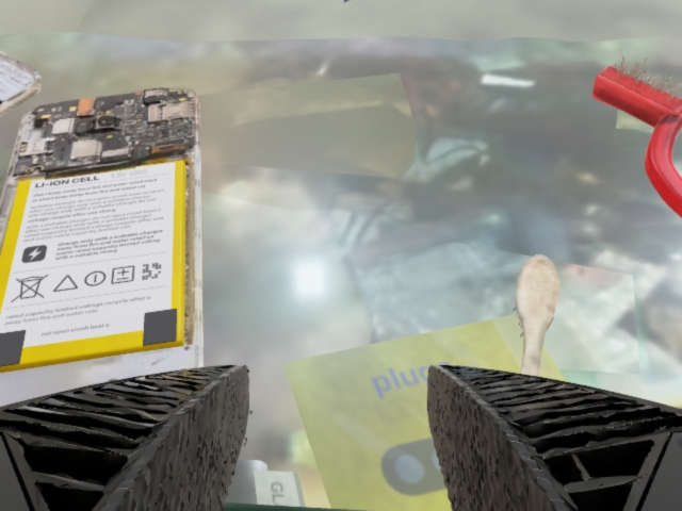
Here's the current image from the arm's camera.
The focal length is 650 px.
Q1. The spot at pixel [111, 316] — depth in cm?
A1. 21 centimetres

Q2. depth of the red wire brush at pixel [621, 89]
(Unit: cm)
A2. 27 centimetres

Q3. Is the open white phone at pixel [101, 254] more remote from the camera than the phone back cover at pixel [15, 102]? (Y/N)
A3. N

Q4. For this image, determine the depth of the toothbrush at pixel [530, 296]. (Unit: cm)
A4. 20 centimetres

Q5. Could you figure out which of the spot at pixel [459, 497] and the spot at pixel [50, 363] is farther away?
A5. the spot at pixel [50, 363]

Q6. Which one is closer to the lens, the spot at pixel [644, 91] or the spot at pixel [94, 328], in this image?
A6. the spot at pixel [94, 328]

